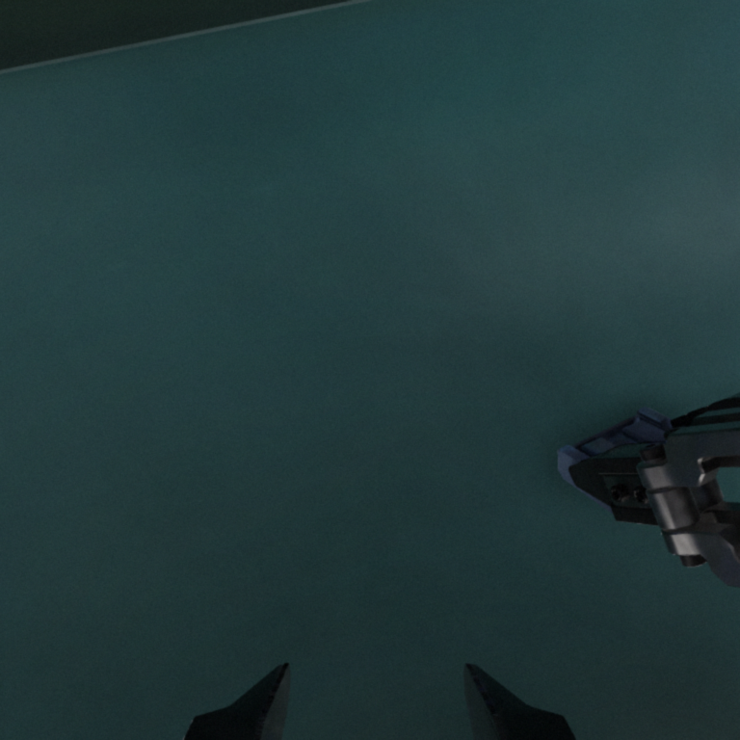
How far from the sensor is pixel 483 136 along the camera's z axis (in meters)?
0.255

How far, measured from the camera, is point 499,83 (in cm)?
25.4

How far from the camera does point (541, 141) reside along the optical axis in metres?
0.256

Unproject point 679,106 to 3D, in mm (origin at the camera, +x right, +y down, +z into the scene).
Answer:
(126, -107, 256)

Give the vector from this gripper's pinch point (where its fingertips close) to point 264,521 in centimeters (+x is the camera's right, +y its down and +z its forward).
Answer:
(-4.5, -0.9, 11.3)

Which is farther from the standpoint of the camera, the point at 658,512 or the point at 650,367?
the point at 650,367

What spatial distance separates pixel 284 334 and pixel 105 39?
0.143 metres

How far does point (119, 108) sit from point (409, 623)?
0.790 ft

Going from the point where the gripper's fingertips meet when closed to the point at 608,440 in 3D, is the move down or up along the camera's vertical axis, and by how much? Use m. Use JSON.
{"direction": "up", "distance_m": 0.045}

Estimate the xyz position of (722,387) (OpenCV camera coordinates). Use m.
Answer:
(0.146, 0.007, 0.263)

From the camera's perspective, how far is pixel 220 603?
0.263m

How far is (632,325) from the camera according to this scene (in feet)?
0.854

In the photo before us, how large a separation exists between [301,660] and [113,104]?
0.239 metres

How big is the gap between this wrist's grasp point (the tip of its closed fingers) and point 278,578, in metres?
0.122

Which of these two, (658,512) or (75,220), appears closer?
(658,512)

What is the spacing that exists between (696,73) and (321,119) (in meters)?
0.153

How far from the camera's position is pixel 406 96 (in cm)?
25.4

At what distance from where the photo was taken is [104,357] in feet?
0.842

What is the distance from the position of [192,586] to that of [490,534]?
4.96 inches

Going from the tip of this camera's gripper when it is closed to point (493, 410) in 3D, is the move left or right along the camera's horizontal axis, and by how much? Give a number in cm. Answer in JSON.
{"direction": "right", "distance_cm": 4.9}

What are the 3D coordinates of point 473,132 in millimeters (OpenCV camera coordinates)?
(42, -96, 255)

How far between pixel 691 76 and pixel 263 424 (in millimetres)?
224

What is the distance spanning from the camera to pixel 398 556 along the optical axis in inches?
10.37

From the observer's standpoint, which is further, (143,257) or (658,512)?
(143,257)

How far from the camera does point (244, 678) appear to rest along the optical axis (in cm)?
26.5
